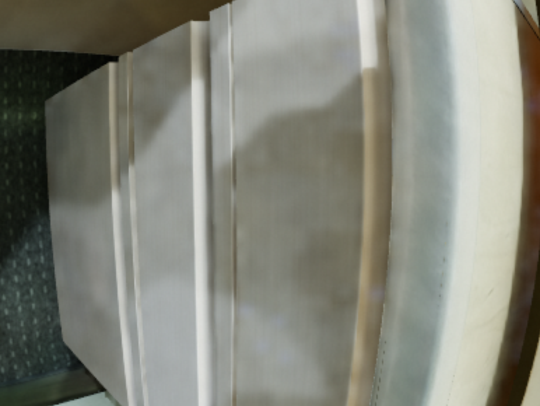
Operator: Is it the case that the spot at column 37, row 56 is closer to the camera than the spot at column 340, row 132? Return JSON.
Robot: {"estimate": false}
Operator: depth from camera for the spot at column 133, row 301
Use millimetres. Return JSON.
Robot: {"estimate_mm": 381}
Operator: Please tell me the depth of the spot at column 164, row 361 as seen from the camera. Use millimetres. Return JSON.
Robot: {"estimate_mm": 350}
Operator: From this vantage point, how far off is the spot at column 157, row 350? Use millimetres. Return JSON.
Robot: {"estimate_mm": 358}
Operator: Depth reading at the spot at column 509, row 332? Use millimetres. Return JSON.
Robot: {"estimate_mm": 186}
